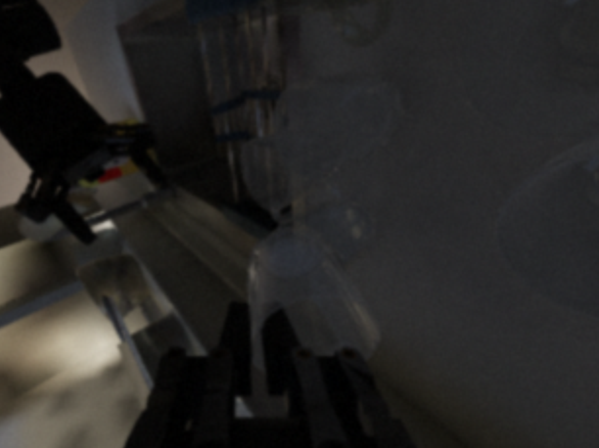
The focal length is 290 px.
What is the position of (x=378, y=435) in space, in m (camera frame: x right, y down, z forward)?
(0.022, 0.065, 0.098)

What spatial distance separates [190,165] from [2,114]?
0.589 m

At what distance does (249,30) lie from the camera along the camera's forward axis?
439mm

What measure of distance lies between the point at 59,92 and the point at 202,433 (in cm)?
37.6

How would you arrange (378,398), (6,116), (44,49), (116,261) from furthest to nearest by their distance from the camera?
(116,261)
(44,49)
(6,116)
(378,398)

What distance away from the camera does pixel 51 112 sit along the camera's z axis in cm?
26.6

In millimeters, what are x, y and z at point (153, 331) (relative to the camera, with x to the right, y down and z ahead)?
(-306, 218, 548)

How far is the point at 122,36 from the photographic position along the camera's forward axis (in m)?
0.599

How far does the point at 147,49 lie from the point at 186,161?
0.300m

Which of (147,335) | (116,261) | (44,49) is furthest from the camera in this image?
(116,261)

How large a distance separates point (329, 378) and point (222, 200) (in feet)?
1.807

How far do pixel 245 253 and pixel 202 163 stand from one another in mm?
414

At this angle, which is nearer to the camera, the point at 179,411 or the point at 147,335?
the point at 179,411

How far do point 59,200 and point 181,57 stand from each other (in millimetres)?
636

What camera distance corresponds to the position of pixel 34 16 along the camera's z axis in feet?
1.057

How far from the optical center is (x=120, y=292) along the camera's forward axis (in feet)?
2.289

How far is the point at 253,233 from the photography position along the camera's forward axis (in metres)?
0.521

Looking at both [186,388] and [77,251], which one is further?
[77,251]

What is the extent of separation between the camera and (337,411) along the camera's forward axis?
0.432ft

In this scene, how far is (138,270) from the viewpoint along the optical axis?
2.447ft

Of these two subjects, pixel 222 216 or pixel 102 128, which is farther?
pixel 222 216

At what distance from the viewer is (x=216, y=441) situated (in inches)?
3.22

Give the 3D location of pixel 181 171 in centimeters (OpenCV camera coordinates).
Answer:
(-36.5, -16.3, 80.9)
